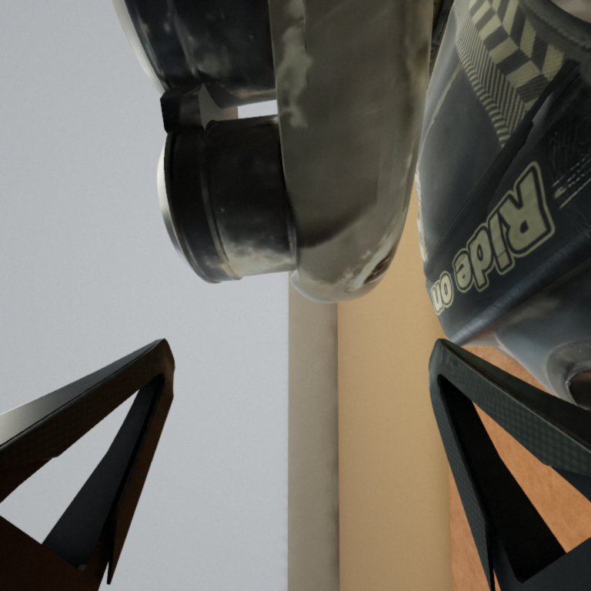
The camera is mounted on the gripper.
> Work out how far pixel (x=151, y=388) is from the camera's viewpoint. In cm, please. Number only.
9.4
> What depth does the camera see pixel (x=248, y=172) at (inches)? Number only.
5.5
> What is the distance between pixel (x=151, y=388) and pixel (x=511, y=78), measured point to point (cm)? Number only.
28.2
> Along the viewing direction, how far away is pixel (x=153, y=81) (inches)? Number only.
5.9
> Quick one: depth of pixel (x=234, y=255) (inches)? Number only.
6.3
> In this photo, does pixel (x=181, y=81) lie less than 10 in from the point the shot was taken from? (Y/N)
Y
